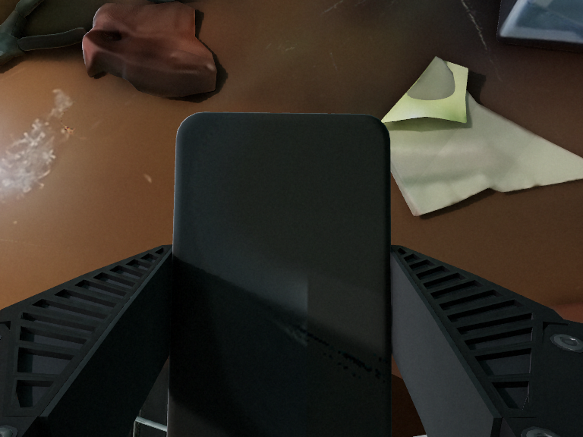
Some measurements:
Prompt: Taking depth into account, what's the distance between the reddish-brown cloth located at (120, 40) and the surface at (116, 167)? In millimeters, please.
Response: Roughly 92 millimeters.

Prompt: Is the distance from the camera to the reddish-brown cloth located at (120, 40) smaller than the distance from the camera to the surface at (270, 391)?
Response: No.

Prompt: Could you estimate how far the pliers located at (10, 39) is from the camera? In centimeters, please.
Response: Roughly 29.0 centimeters.

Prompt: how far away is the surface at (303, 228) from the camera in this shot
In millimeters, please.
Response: Roughly 110 millimeters.

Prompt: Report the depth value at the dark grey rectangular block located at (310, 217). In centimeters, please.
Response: Roughly 11.0 centimeters.

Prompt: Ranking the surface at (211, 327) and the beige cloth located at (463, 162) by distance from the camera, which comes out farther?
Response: The beige cloth located at (463, 162).

